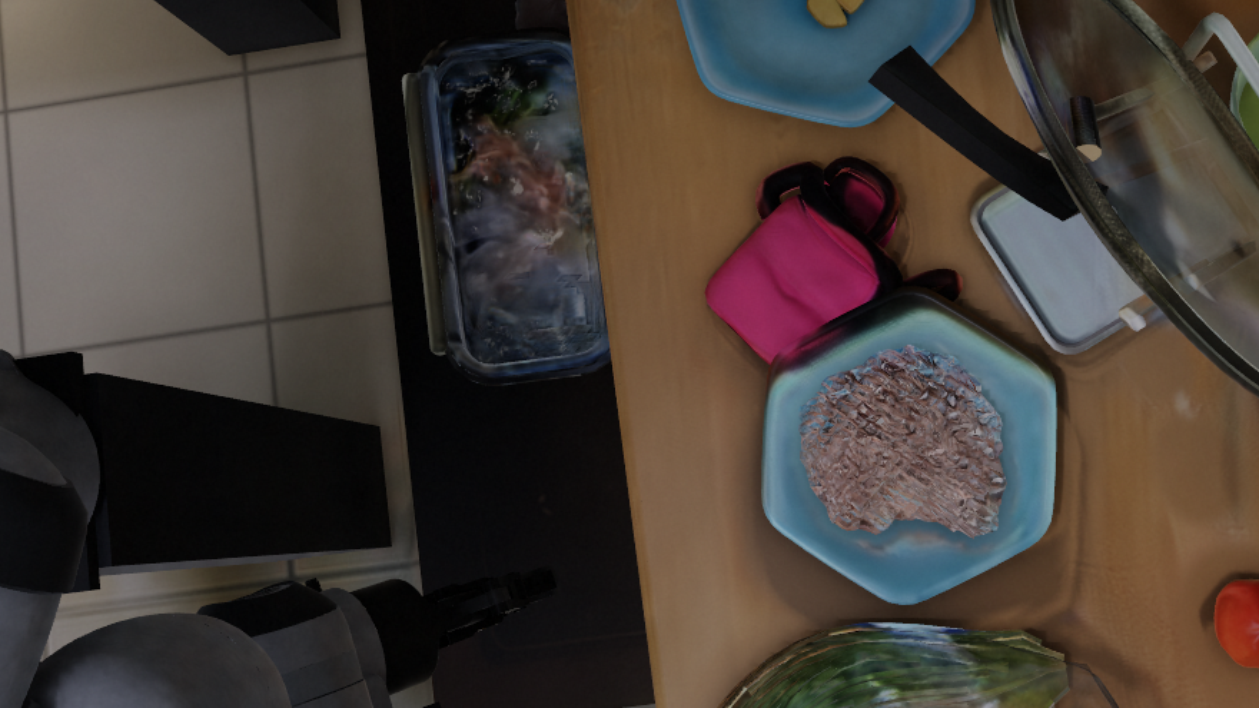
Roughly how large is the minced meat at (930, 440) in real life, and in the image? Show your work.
True size: about 13.5 cm
Opposite edges: (801, 435), (1002, 444)
Apparent size = sqrt((1002 - 801)^2 + (444 - 435)^2) = 201 px
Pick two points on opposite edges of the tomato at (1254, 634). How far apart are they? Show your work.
True size: about 5.6 cm
Opposite edges: (1254, 579), (1254, 667)
Apparent size = 667 - 579 = 88 px
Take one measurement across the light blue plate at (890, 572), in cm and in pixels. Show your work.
True size: about 21.3 cm
Opposite edges: (908, 286), (908, 604)
Apparent size = 604 - 286 = 318 px
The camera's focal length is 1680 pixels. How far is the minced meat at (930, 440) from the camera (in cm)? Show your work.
Depth = focal length * true size / apparent size = 1680 * 13.5 / 201 = 112.8 cm
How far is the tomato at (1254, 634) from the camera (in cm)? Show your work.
Depth = focal length * true size / apparent size = 1680 * 5.6 / 88 = 106.9 cm
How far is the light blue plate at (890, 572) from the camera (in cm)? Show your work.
Depth = focal length * true size / apparent size = 1680 * 21.3 / 318 = 112.5 cm
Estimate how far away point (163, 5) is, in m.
1.838
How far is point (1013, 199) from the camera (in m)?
1.164
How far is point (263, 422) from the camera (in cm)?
156.5
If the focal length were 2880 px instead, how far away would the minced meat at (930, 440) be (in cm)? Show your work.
Depth = focal length * true size / apparent size = 2880 * 13.5 / 201 = 193.4 cm
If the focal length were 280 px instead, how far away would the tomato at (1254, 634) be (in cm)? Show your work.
Depth = focal length * true size / apparent size = 280 * 5.6 / 88 = 17.8 cm
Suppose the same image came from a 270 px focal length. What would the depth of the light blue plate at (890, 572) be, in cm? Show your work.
Depth = focal length * true size / apparent size = 270 * 21.3 / 318 = 18.1 cm
